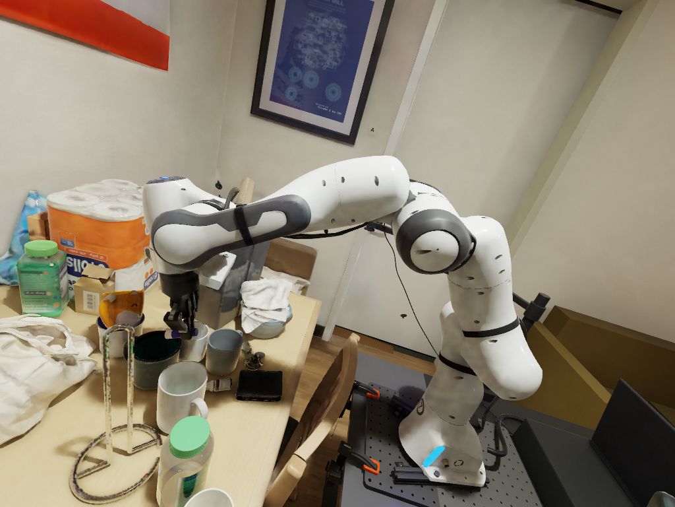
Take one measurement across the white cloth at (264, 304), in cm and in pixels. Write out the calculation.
Physical span ≈ 15.1 cm
Edges: (244, 306), (288, 303)
Span in the image = √((288 - 244)² + (306 - 303)²) = 44 px
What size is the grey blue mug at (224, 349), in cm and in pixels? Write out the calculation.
Physical span ≈ 11.9 cm
Edges: (221, 374), (227, 328)
Span in the image = √((227 - 221)² + (374 - 328)²) = 46 px
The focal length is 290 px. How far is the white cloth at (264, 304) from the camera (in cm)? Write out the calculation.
Depth = focal length × physical span / span in the image = 290 × 15.1 / 44 = 99.5 cm
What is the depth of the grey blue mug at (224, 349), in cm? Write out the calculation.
Depth = focal length × physical span / span in the image = 290 × 11.9 / 46 = 75.0 cm
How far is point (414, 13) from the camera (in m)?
1.456
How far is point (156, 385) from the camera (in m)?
0.664
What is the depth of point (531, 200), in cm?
173.2
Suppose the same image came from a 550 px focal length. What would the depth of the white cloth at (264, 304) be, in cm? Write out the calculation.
Depth = focal length × physical span / span in the image = 550 × 15.1 / 44 = 188.8 cm
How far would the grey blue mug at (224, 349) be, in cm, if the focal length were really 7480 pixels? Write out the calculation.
Depth = focal length × physical span / span in the image = 7480 × 11.9 / 46 = 1935.0 cm
